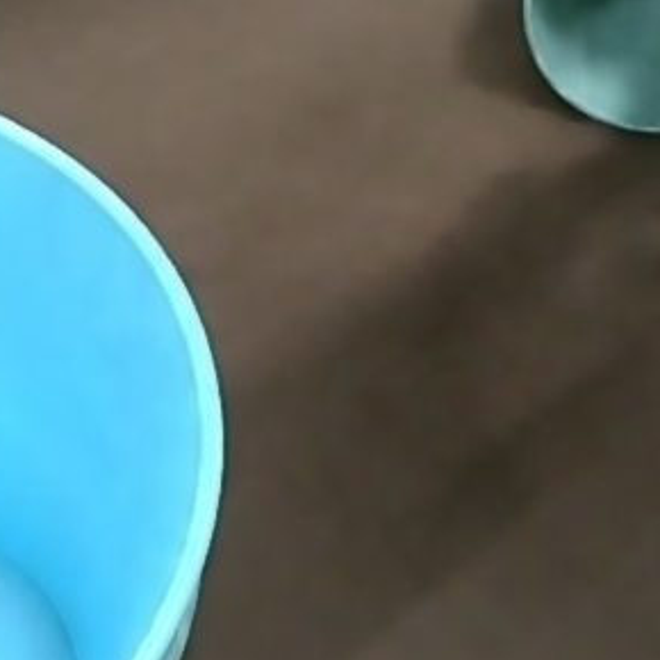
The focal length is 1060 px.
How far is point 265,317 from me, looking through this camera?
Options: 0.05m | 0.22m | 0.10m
0.22m
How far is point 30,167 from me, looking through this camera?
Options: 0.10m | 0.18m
0.10m
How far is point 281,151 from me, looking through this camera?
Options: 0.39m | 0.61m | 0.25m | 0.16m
0.25m
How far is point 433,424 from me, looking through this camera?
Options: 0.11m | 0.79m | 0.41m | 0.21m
0.21m
